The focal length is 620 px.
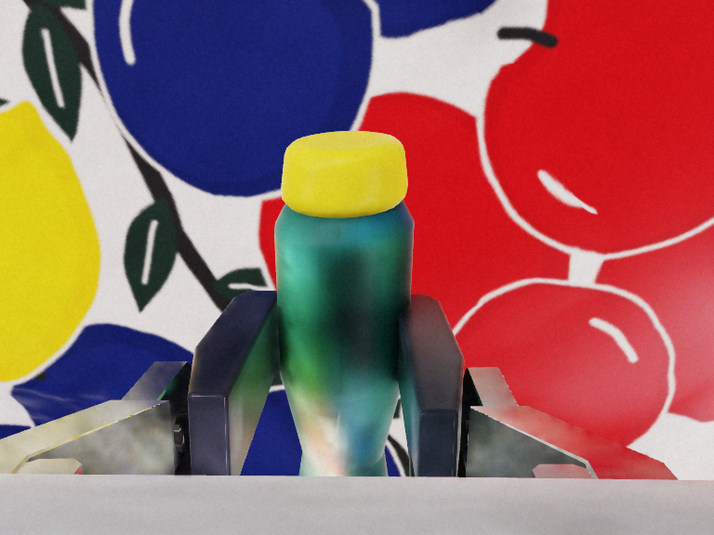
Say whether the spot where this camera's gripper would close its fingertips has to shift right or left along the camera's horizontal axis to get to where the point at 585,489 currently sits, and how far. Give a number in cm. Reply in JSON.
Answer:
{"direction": "right", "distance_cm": 1.9}

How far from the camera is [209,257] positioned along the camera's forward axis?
272mm

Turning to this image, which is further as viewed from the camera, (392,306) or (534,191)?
(534,191)

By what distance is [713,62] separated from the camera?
233mm

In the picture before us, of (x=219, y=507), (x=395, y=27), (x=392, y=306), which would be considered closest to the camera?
(x=219, y=507)

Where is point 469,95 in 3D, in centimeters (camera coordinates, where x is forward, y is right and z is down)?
(24.0, 4.4, -6.7)

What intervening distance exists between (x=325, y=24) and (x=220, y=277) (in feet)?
0.378

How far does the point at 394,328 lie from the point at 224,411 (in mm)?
49

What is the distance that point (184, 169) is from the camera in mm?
259

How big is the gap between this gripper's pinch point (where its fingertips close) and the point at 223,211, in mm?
142

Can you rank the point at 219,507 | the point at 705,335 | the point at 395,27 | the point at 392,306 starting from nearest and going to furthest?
the point at 219,507 < the point at 392,306 < the point at 395,27 < the point at 705,335

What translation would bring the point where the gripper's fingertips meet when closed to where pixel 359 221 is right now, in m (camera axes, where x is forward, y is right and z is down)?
(-0.025, 0.003, -0.021)

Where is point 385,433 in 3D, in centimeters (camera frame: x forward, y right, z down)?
(13.7, 0.6, 3.7)

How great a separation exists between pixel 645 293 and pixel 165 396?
239 millimetres

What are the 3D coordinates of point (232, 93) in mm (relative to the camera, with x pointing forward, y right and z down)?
(246, -49, -69)

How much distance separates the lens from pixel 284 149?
0.253 meters

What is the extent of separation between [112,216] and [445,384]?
21.6 centimetres

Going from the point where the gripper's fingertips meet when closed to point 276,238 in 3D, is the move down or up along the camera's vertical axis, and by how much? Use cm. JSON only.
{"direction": "up", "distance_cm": 1.8}

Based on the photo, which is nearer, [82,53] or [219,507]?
[219,507]

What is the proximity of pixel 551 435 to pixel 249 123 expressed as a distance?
0.206 meters

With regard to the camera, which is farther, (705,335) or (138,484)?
(705,335)

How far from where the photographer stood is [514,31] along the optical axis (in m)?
0.232

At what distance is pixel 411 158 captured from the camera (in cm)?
25.1

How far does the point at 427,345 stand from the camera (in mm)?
105

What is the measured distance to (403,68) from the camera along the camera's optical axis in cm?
23.9

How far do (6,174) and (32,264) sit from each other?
0.132 feet

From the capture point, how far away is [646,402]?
0.948 ft
